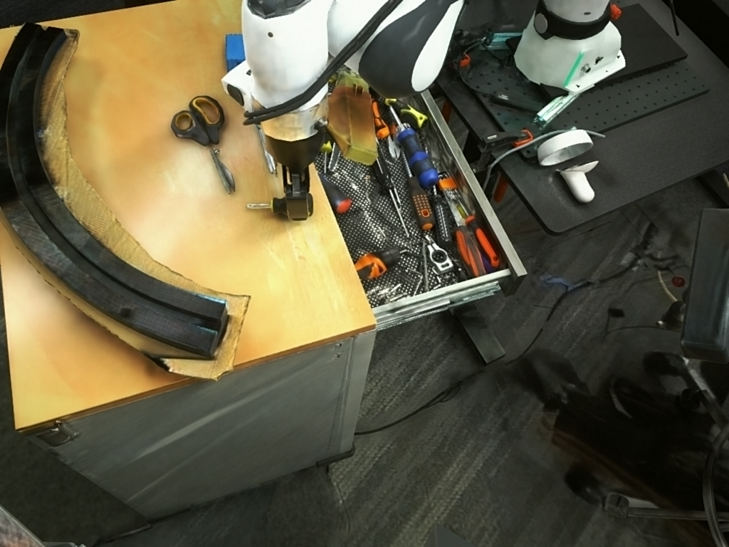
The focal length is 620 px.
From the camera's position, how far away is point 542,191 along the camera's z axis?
44.22 inches

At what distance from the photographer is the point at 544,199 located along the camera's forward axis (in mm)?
1115

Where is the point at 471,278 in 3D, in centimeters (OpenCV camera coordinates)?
(17.6, 0.8, 102.7)

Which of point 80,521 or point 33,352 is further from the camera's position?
point 80,521

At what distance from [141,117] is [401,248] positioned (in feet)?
1.524

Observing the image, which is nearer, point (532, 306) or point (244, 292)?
point (244, 292)

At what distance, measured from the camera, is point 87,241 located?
0.780 meters

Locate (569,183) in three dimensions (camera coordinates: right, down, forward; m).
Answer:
(0.365, -0.160, 1.113)

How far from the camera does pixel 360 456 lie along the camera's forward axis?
5.308 feet

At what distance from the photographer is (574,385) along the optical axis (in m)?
1.756

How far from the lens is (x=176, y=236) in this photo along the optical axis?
88.1 centimetres

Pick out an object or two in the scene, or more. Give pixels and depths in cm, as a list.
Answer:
- blue-handled screwdriver (421, 170): 108.0 cm
- open drawer (458, 293): 97.2 cm
- black handled scissors (208, 126): 97.1 cm
- black curved track (181, 325): 73.0 cm
- white vr controller (561, 143): 107.2 cm

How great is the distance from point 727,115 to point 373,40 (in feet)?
3.125

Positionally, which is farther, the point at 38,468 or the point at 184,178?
the point at 38,468

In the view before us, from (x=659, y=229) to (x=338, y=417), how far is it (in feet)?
4.612

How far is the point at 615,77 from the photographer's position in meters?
1.218

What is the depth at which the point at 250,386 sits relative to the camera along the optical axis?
0.872 metres

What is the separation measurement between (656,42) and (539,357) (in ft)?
2.901
